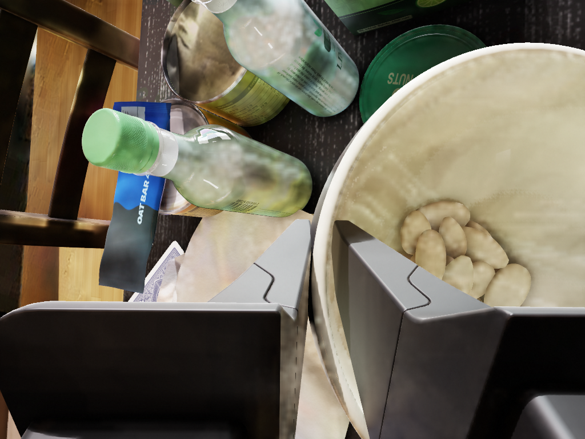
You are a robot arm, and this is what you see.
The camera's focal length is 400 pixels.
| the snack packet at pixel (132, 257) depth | 11.4 inches |
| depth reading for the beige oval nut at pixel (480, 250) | 5.8 inches |
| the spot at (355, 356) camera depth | 3.5 inches |
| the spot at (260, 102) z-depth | 11.7 inches |
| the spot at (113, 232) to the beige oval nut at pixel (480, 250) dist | 10.0 inches |
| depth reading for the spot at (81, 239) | 29.6 inches |
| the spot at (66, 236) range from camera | 28.7 inches |
